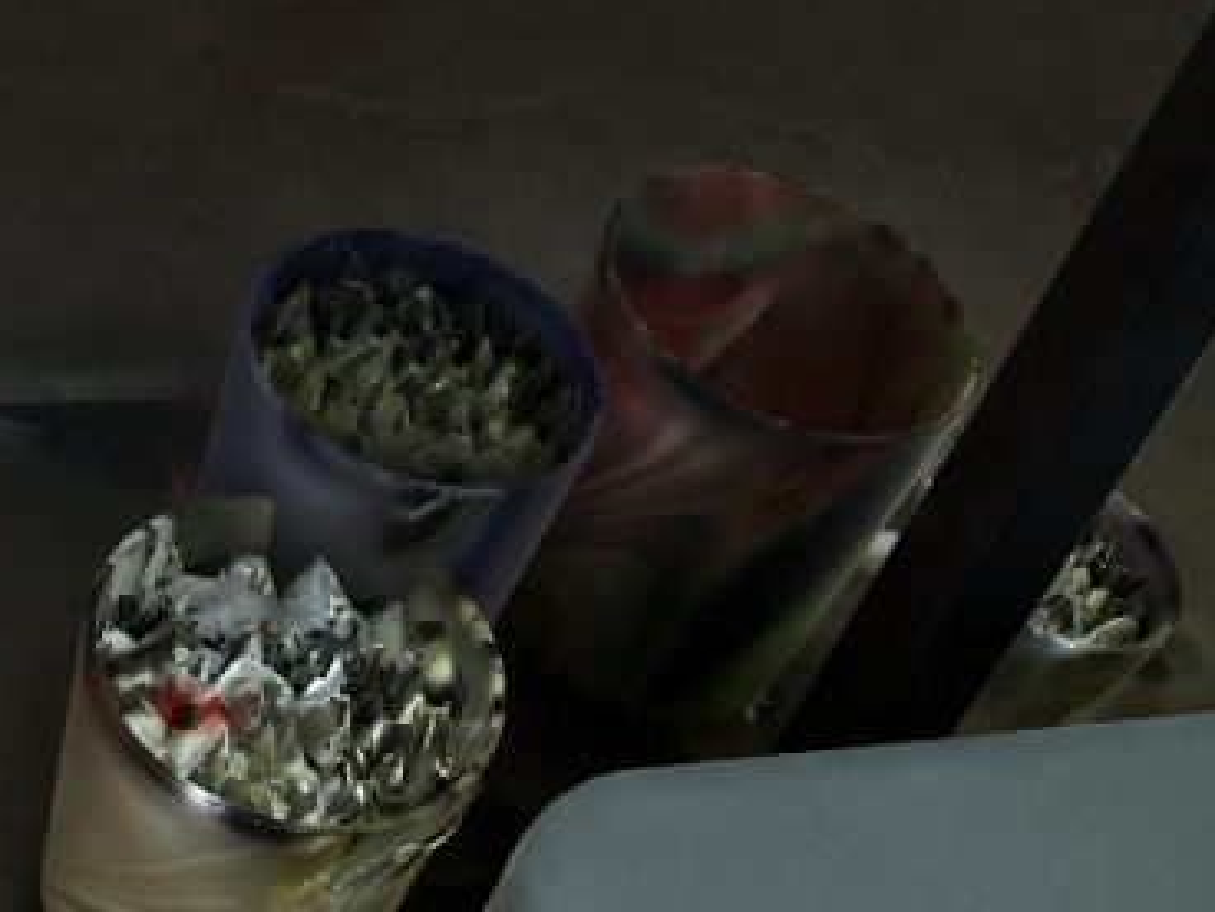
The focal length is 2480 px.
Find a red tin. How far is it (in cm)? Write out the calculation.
Position in the image: (777, 351)
Edge pixels: (646, 723), (830, 195)
Apparent size = √((830 - 646)² + (723 - 195)²) = 559 px
Physical size ≈ 25.4 cm
Distance from the camera = focal length · physical size / apparent size = 2480 · 25.4 / 559 = 112.7 cm
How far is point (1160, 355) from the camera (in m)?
0.887
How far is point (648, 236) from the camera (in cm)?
112.0
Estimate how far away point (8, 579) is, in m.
1.069
